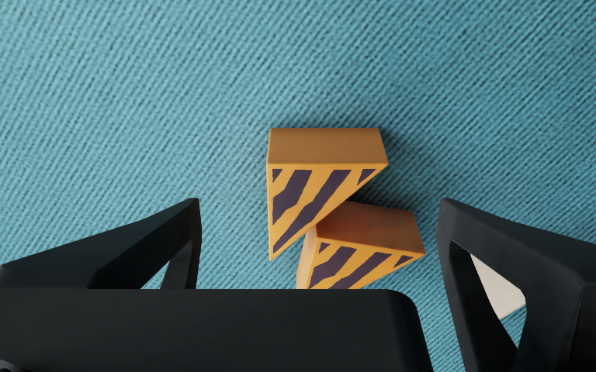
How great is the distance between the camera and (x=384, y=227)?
8.55 inches

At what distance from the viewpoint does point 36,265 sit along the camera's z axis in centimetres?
9.6

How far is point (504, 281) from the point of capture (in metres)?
0.233

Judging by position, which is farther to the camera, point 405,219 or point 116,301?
point 405,219

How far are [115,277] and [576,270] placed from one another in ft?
0.255

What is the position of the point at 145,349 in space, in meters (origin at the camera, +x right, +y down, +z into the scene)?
(-0.022, 0.024, 0.083)

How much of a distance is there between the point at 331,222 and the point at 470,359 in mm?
82

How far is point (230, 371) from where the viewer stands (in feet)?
0.257

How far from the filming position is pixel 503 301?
233 millimetres

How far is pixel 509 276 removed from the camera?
11.9 cm

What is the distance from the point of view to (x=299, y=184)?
192 millimetres

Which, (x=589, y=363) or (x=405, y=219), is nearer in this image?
(x=589, y=363)

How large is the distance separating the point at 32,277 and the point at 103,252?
1.5cm

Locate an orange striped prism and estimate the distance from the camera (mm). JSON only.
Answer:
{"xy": [333, 172], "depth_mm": 190}

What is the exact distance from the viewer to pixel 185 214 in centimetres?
14.8

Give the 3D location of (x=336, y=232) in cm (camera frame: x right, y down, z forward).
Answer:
(1.4, 1.7, 20.8)

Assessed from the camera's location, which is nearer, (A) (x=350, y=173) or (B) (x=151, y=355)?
(B) (x=151, y=355)
